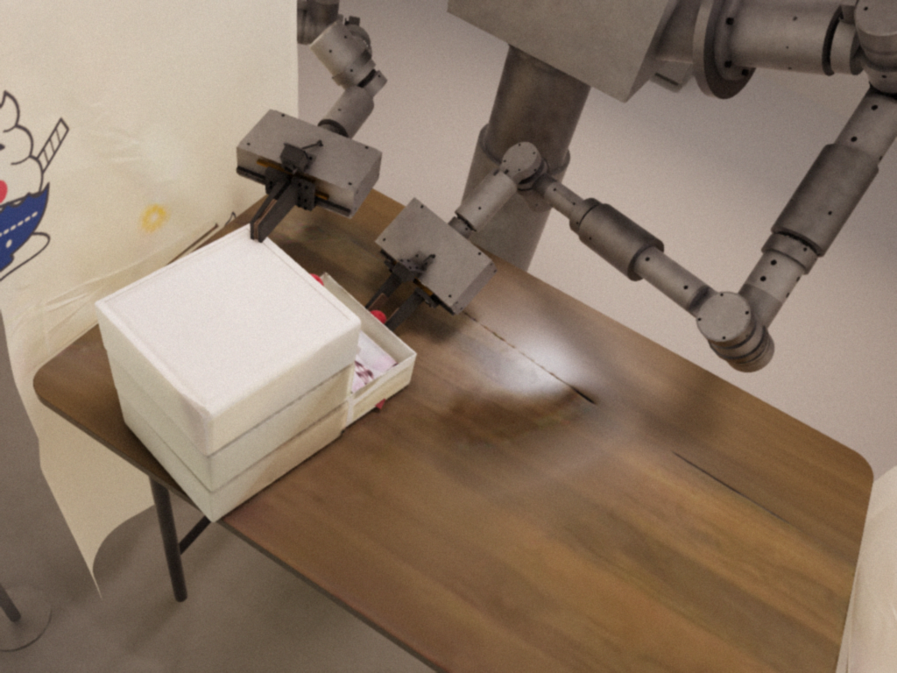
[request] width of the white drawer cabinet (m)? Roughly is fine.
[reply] 0.33 meters
